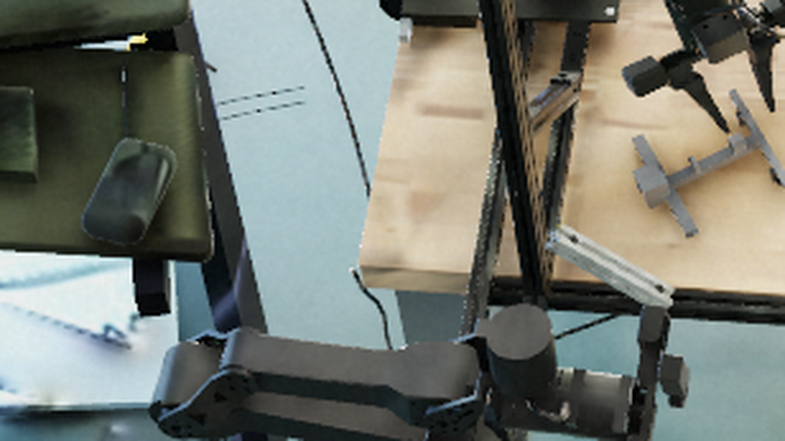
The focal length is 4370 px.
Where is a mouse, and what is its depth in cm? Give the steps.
Location: (136, 164)
Edge pixels: (105, 239), (152, 145)
Size in the image = √((152 - 105)² + (239 - 145)²) = 105 px
True size ≈ 10.4 cm
Depth = focal length · true size / size in the image = 4370 · 10.4 / 105 = 432.8 cm
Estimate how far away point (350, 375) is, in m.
3.767
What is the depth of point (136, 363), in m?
4.869
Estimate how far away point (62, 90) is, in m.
4.221
